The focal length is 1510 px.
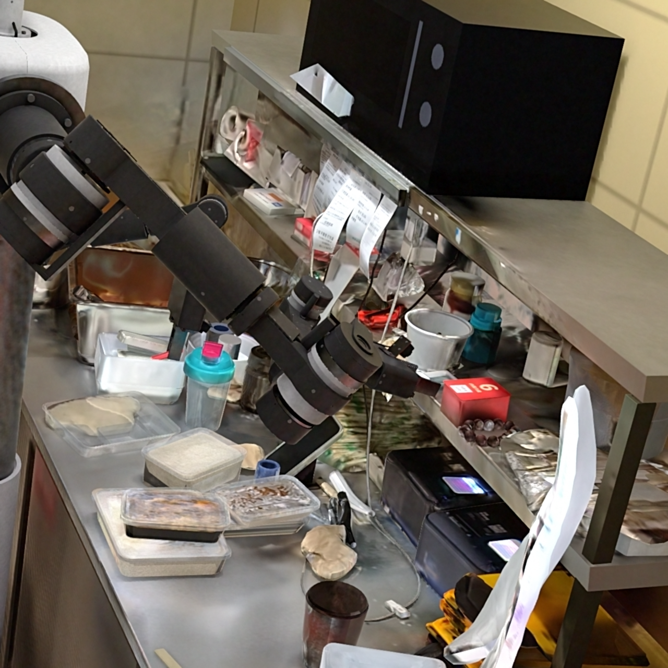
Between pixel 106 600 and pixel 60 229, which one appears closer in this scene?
pixel 60 229

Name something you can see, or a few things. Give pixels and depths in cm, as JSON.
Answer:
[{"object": "shaker bottle", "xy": [214, 370], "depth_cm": 273.1}, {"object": "small clear food box", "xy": [186, 534], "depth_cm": 233.2}]

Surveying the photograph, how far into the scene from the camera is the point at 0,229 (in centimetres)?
184.1

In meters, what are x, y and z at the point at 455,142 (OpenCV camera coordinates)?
(0.196, -0.308, 2.432)

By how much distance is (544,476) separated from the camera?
211.9 centimetres

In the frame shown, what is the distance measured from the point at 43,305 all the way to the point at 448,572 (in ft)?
3.958

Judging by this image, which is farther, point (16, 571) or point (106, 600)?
point (16, 571)

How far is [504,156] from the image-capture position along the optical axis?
8.135 feet

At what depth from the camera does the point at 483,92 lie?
2.412m

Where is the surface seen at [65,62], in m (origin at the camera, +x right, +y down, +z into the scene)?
(-0.371, -0.374, 2.086)

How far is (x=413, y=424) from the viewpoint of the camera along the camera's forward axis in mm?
2852

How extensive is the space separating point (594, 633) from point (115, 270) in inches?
55.89

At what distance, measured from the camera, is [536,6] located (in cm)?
261.6

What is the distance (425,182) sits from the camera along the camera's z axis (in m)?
2.457

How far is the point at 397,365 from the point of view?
231.5cm

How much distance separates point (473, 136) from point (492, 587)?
0.722 meters

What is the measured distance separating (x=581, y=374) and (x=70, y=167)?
0.884 m

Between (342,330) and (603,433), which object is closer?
(342,330)
